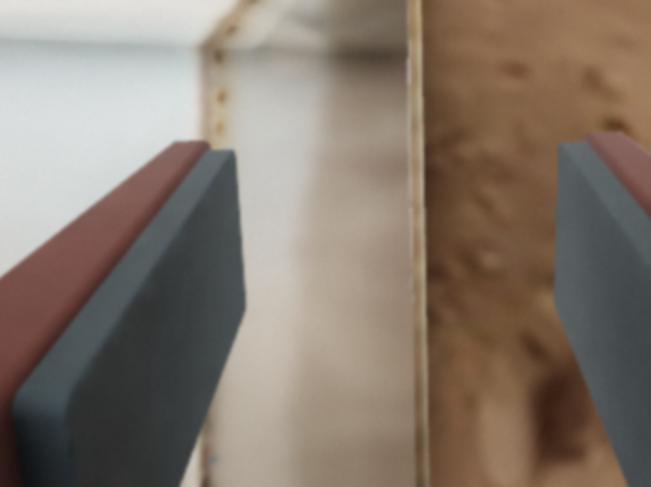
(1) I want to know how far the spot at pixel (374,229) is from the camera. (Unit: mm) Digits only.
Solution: 160
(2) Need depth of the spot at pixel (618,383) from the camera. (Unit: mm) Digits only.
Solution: 80
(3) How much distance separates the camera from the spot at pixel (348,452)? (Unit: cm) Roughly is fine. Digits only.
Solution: 16
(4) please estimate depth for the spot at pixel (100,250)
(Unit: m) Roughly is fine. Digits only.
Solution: 0.08
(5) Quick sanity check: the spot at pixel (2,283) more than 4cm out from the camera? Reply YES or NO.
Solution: YES.
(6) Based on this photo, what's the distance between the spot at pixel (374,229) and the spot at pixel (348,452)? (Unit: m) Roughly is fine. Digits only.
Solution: 0.04
